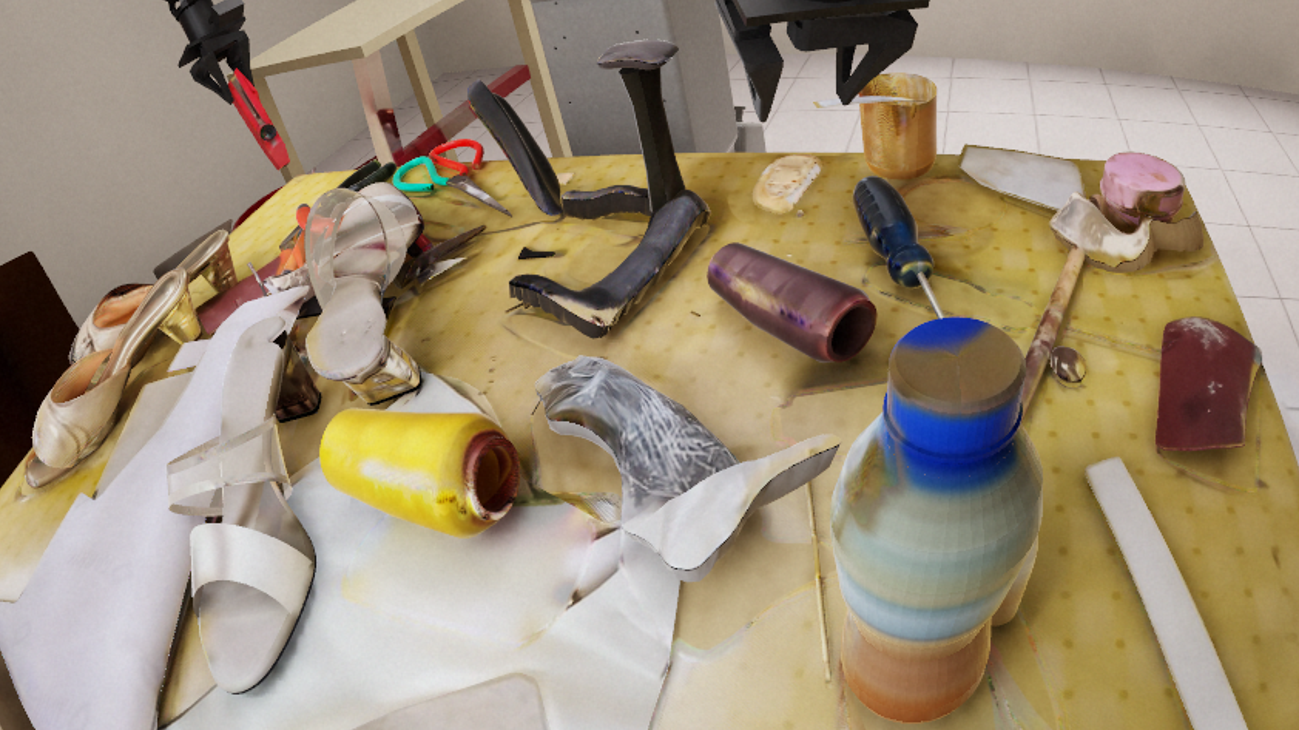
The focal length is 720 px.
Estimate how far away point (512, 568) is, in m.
0.35
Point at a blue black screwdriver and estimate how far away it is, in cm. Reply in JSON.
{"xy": [887, 227], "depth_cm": 50.3}
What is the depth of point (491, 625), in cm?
32.3
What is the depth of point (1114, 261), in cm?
46.9
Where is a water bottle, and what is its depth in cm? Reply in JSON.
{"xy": [944, 570], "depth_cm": 17.8}
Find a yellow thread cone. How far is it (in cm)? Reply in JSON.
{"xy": [412, 457], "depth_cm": 33.7}
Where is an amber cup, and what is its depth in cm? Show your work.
Pixel: (897, 136)
Edges: (861, 126), (936, 124)
Size in the image = sqrt((936 - 861)^2 + (126 - 124)^2) = 75 px
Physical size ≈ 6.4 cm
Depth = focal length * physical size / size in the image = 720 * 6.4 / 75 = 61.4 cm
